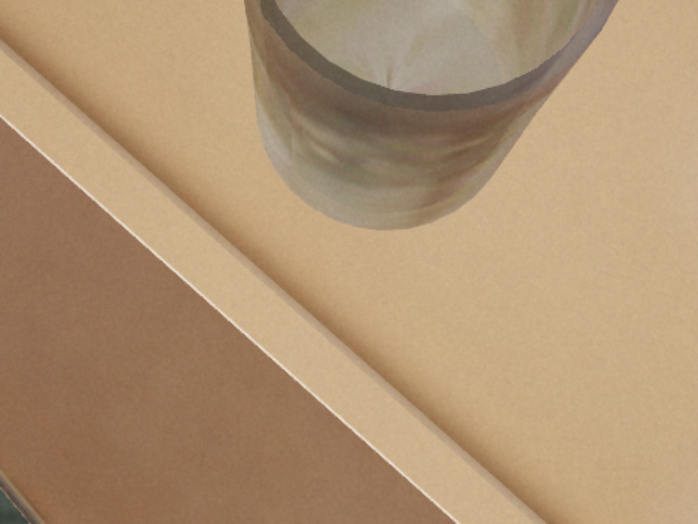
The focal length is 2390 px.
what is distance of the spot at pixel <441, 314> to the camera
a) 54.8 cm b) 538.2 cm c) 251.3 cm d) 117.3 cm
=> a
What's the spatial distance between the spot at pixel <512, 195> and the spot at pixel <414, 478>?
a) 7.1 cm b) 3.3 cm
=> a
Quick one: depth of the spot at pixel <535, 441>?
a) 54.4 cm b) 36.6 cm c) 80.9 cm d) 24.6 cm
=> a
So how far away from us is the spot at pixel <472, 390> in this picture?
a) 54.5 cm b) 32.4 cm
=> a
What's the distance from my viewpoint to the spot at pixel <512, 195>?
a) 55.3 cm b) 38.9 cm
=> a
Compute the depth of the spot at pixel <418, 405> in camera coordinates.
a) 38.3 cm b) 54.4 cm
=> b
Could you estimate how far the spot at pixel <414, 478> is from the camera?
a) 53.2 cm b) 101.7 cm
=> a
Find the depth of the spot at pixel <506, 295>.
a) 99.6 cm b) 54.9 cm c) 180.4 cm
=> b
